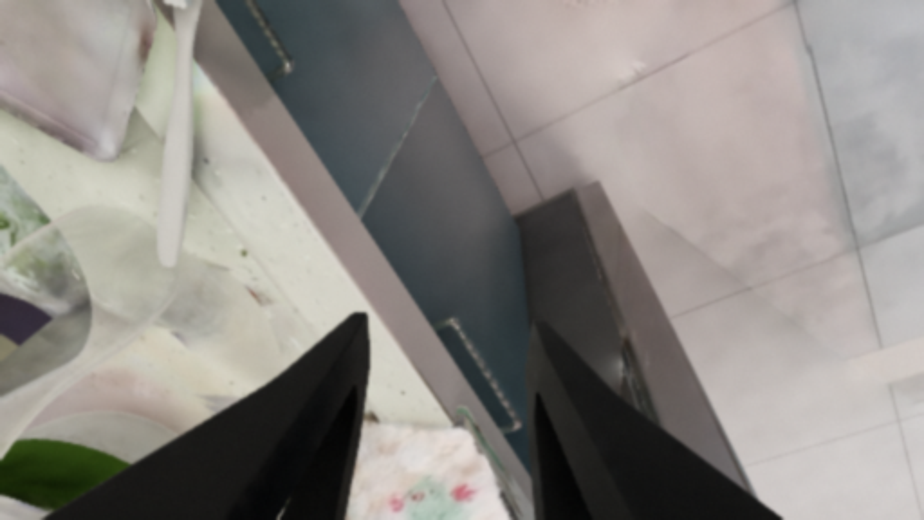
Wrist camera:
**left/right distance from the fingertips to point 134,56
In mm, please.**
Roughly 157 mm left for point 134,56.

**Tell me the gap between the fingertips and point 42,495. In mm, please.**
I estimate 298 mm.

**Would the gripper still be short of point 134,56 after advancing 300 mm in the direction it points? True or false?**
False

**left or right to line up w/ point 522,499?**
Easy: right.

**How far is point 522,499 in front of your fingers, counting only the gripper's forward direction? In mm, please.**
Roughly 164 mm ahead of the tips.

